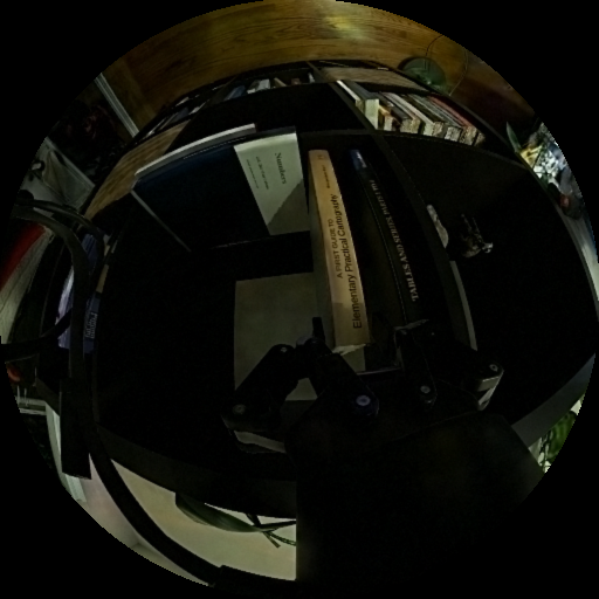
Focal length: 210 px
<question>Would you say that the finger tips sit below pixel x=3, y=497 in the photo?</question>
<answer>No.</answer>
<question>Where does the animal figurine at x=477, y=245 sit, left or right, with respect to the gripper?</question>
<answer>Right.</answer>
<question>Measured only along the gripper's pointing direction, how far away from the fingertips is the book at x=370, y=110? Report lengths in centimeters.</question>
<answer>19.9 cm.</answer>
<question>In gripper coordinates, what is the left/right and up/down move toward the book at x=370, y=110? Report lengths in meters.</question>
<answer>Right: 0.088 m, up: 0.319 m.</answer>
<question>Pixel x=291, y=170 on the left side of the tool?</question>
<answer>Yes.</answer>
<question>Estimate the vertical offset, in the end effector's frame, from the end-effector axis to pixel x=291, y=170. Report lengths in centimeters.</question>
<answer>Up: 15.0 cm.</answer>
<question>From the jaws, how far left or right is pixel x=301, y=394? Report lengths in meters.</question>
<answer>Left: 0.038 m.</answer>
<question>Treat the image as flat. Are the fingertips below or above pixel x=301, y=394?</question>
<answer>Above.</answer>
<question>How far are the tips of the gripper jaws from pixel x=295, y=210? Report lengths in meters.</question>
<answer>0.197 m.</answer>
